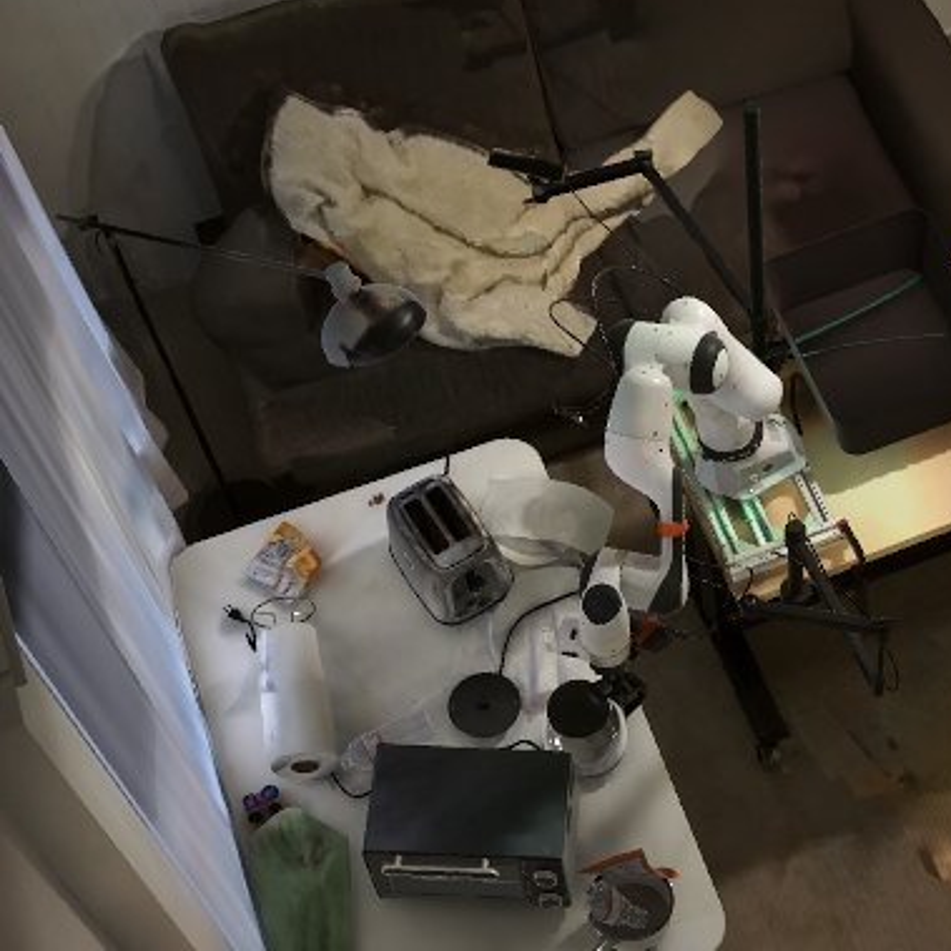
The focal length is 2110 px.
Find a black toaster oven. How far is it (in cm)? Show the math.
Position in the image: (435, 826)
Endpoints: (366, 818), (576, 830)
Size in pixels = sqrt((576 - 366)^2 + (830 - 818)^2) = 210 px
Real size ≈ 37.8 cm
Depth = focal length * real size / size in pixels = 2110 * 37.8 / 210 = 379.8 cm
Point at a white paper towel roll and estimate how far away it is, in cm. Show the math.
Position in the image: (292, 736)
Endpoints: (283, 625), (305, 780)
Size in pixels = sqrt((305 - 283)^2 + (780 - 625)^2) = 157 px
Real size ≈ 30.2 cm
Depth = focal length * real size / size in pixels = 2110 * 30.2 / 157 = 405.9 cm
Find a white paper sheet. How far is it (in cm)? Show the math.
Position in the image: (550, 520)
Endpoints: (484, 498), (611, 525)
Size in pixels = sqrt((611 - 484)^2 + (525 - 498)^2) = 130 px
Real size ≈ 26.5 cm
Depth = focal length * real size / size in pixels = 2110 * 26.5 / 130 = 430.1 cm
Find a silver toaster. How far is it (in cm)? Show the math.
Position in the image: (430, 535)
Endpoints: (406, 488), (481, 612)
Size in pixels = sqrt((481 - 406)^2 + (612 - 488)^2) = 145 px
Real size ≈ 28.6 cm
Depth = focal length * real size / size in pixels = 2110 * 28.6 / 145 = 416.2 cm
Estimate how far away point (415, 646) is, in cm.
415.5
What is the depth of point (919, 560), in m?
4.834
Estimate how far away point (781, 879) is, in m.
4.635
